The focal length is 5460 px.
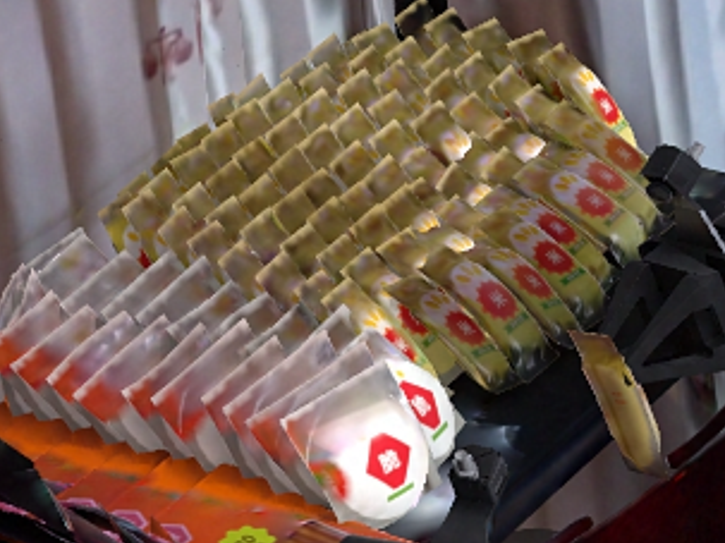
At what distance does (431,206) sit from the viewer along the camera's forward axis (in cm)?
381.1

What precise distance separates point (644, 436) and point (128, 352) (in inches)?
14.82

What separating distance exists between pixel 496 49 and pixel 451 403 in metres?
0.401

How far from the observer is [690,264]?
349.6cm

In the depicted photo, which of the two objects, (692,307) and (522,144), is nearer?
(692,307)

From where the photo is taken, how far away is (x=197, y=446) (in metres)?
3.586

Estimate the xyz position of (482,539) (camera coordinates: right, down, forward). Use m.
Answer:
(0.069, 0.154, 3.148)

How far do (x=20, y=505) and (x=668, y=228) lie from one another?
0.643 m

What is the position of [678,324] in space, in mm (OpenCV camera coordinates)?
(200, 33, 3466)

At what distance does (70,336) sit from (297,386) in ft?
0.609

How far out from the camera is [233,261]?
3724 mm

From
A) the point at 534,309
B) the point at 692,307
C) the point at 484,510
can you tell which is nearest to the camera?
the point at 484,510

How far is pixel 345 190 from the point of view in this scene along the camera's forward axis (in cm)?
385.2

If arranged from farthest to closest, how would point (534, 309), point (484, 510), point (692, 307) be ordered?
point (534, 309) > point (692, 307) > point (484, 510)

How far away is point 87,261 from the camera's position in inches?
148.66

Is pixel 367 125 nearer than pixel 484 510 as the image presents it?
No

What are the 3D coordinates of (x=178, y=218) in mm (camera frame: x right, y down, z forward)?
(-127, -36, 3774)

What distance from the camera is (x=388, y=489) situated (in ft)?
11.654

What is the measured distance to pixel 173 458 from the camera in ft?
11.820

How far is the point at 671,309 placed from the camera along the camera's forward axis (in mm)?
3464

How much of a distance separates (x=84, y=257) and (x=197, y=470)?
24.6 cm

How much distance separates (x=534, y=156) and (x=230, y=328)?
340 millimetres
